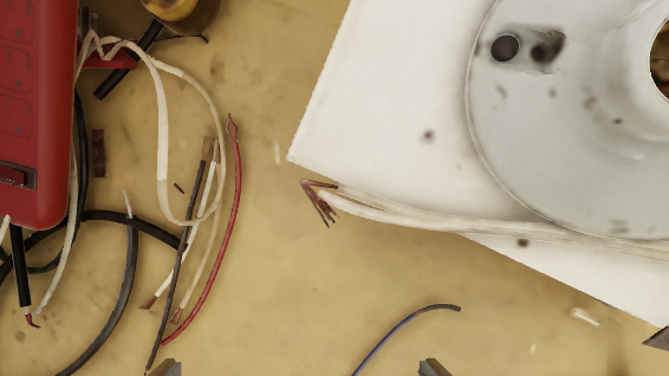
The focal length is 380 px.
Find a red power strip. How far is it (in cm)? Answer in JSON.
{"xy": [21, 140], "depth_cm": 26.4}
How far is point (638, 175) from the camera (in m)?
0.13
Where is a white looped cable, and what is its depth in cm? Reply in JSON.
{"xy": [162, 128], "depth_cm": 23.5}
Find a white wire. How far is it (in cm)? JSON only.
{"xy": [458, 222], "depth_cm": 15.2}
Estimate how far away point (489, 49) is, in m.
0.14
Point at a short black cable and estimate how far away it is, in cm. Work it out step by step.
Position in the image: (103, 94)
Edges: (95, 97), (124, 68)
Size in pixels = sqrt((124 - 95)^2 + (97 - 68)^2) = 41 px
Real size: about 3.4 cm
Distance from the camera = focal length * real size / size in pixels = 380 * 3.4 / 41 = 31.5 cm
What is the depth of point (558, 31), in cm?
12.8
